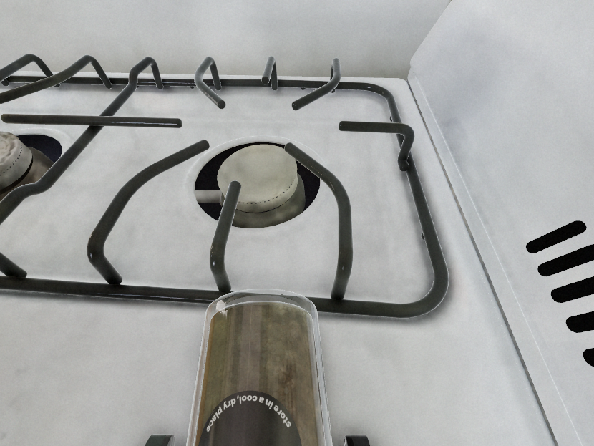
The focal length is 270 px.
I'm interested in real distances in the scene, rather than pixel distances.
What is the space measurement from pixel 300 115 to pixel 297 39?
122mm

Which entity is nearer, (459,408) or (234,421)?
(234,421)

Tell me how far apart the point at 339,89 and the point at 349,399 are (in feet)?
0.87

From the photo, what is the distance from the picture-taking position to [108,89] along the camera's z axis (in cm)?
28.2

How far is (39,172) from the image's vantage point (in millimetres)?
227

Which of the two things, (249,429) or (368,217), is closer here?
(249,429)

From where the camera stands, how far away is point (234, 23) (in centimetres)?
32.0

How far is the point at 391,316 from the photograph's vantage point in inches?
5.11

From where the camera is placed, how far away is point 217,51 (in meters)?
0.34

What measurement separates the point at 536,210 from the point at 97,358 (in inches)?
7.97

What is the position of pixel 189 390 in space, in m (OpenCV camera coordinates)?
(-0.045, 0.069, 0.107)

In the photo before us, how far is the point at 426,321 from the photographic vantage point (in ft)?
0.43

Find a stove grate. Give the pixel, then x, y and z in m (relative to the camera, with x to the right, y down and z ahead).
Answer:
(439,290), at (0.069, 0.034, 0.136)

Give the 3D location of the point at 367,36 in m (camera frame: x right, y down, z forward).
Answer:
(0.080, -0.217, 0.325)

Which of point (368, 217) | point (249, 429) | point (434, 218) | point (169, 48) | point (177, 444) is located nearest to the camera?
point (249, 429)

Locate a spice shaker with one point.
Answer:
(245, 432)

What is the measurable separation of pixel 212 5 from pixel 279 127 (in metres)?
0.18

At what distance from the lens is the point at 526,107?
0.471ft

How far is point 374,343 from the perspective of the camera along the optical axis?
0.12m
